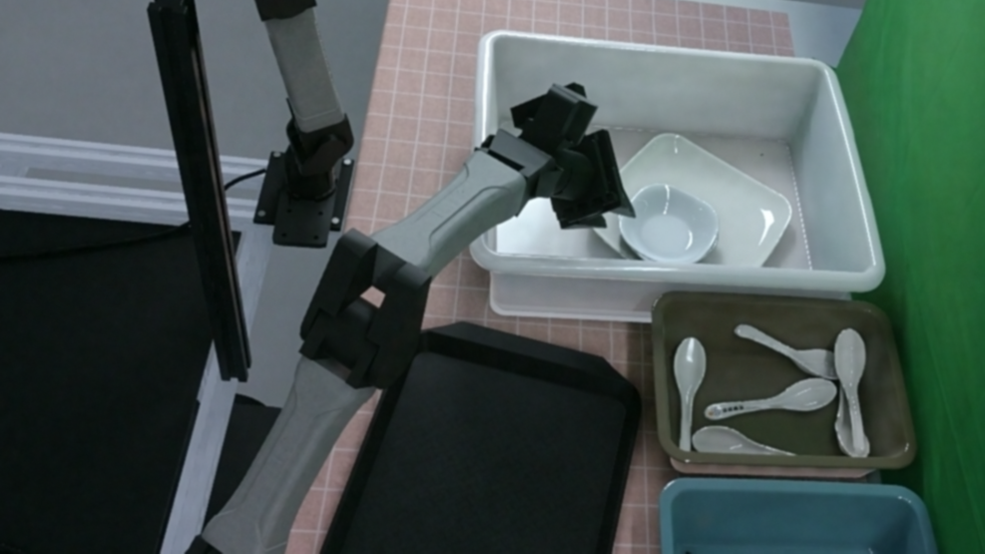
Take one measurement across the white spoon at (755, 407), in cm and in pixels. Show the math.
Real size ≈ 16.4 cm
Endpoints: (710, 419), (836, 387)
Apparent size = √((836 − 710)² + (419 − 387)²) = 130 px
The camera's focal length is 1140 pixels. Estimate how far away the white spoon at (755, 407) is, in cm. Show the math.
Depth = focal length × real size ÷ apparent size = 1140 × 16.4 ÷ 130 = 143.8 cm
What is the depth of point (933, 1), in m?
1.418
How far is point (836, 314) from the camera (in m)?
1.427
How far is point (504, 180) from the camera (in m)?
1.143
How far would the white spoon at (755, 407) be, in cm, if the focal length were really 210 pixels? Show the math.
Depth = focal length × real size ÷ apparent size = 210 × 16.4 ÷ 130 = 26.5 cm
